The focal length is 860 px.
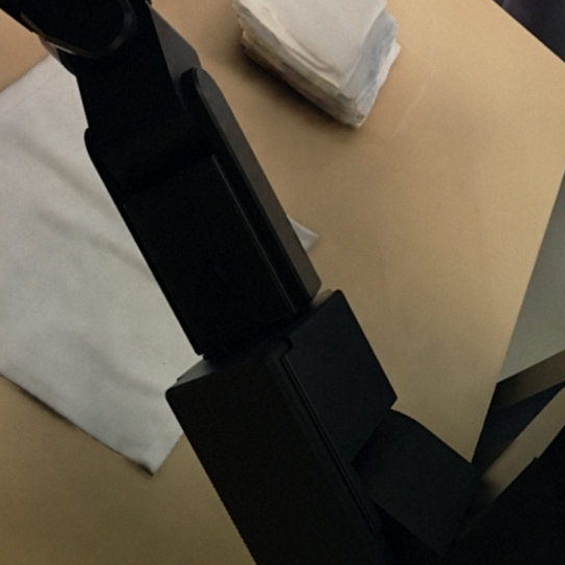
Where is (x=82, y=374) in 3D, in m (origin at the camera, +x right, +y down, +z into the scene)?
(-0.156, 0.071, 0.678)

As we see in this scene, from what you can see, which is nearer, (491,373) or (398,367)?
(398,367)

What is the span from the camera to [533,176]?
1075mm

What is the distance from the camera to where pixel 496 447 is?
0.850 m

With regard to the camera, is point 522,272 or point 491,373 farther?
point 522,272

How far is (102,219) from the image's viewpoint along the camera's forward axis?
74.4 cm

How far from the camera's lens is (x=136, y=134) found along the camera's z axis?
0.475 metres

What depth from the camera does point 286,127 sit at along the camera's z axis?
90.2 cm

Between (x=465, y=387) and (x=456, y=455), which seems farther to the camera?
(x=465, y=387)

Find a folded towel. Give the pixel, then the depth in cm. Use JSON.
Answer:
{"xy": [326, 4], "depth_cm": 92.0}

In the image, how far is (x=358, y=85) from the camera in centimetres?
90.9

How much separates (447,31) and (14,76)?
0.599 m

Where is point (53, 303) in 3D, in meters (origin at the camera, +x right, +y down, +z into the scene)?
(-0.183, 0.017, 0.692)

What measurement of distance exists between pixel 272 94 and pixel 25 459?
0.466 metres

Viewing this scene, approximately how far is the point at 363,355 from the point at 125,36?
0.756 feet

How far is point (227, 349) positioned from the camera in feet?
1.661

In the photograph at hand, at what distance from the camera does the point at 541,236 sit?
40.60 inches

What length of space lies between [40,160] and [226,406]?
369mm
